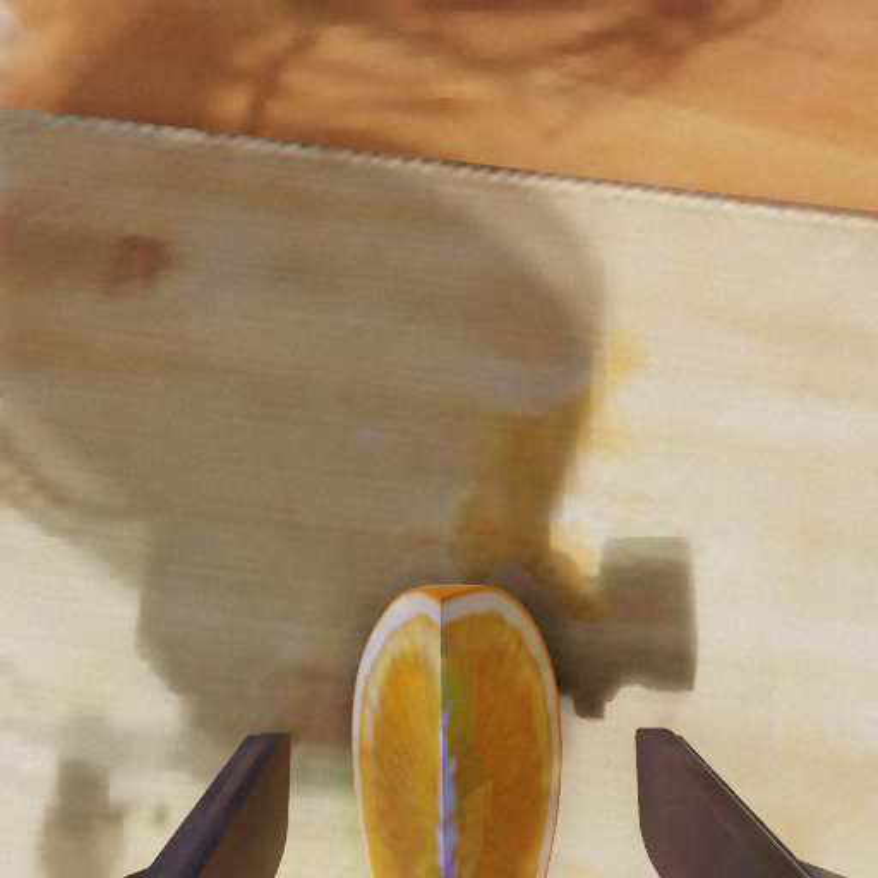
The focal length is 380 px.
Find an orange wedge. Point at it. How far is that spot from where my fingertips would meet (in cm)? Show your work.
Where the fingertips would meet: at (461, 758), depth ≈ 8.0 cm
Orange wedge: at (457, 661), depth ≈ 6.8 cm
Forward = object depth − fingertip depth = 6.8 − 8.0 = -1.2 cm
Right of the fingertips ≈ -0.1 cm
Down from the fingertips ≈ -2.7 cm
Straight-line distance = √(forward² + right² + down²) = √((-1.2)² + (-0.1)² + (-2.7)²) = 3.0 cm
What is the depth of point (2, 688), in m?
0.101
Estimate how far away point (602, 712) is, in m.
0.100
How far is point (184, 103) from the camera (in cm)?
13.7
